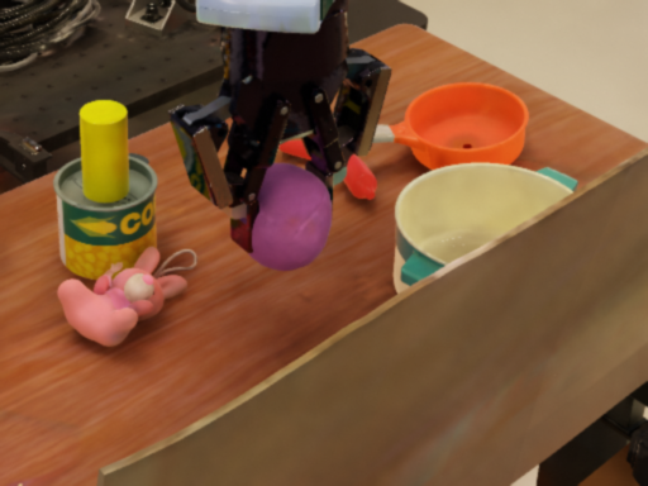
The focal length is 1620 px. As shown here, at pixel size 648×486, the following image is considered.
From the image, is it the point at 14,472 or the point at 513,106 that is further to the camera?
the point at 513,106

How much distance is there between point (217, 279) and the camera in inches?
41.16

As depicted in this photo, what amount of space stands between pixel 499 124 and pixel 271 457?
49.7 cm

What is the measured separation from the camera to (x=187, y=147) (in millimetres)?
913

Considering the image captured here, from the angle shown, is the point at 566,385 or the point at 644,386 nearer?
the point at 566,385

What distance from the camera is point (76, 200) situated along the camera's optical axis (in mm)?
1024

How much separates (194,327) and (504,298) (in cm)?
22.8

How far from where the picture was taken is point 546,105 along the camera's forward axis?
1245 mm

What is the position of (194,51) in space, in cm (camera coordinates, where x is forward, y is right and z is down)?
(136.1, -10.9, -16.1)

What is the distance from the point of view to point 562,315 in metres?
0.95

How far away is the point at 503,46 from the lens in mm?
2922

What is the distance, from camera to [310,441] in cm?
78.8

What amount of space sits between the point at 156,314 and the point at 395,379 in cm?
23.9

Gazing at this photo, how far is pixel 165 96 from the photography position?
131.0 cm

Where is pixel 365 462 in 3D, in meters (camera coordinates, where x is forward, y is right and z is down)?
(0.859, 0.022, 0.117)

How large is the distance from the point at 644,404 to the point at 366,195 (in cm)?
29.6
